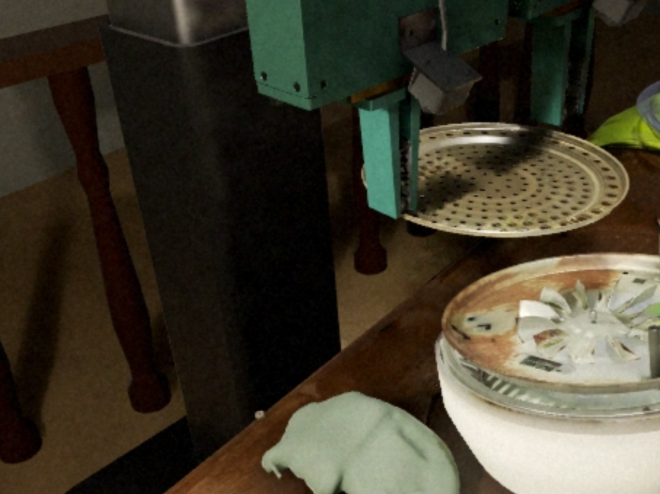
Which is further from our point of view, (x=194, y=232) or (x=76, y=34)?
(x=76, y=34)

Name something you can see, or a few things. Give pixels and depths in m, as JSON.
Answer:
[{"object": "perforated round grille", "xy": [442, 140], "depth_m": 0.590}, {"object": "metal fan wheel", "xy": [580, 343], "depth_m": 0.466}]

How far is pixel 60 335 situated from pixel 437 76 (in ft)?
5.822

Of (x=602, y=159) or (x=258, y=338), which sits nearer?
(x=602, y=159)

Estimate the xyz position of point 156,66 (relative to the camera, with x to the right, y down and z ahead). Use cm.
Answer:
(-13.7, -14.3, 62.9)

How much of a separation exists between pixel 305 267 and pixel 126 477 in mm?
461

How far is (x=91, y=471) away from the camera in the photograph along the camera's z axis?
1574 millimetres

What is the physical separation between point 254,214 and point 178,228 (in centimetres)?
7.6

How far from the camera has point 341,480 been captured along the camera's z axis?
1.592 ft

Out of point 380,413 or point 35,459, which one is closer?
point 380,413

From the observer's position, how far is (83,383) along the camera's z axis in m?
1.815

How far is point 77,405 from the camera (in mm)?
1750

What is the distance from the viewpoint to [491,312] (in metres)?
0.534

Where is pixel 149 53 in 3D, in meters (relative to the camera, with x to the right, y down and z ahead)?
(-0.143, -0.153, 0.629)

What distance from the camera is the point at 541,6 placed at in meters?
0.481

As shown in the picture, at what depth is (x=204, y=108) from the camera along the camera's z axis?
0.622 metres

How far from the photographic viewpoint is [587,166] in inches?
21.39

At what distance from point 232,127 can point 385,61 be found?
10.21 inches
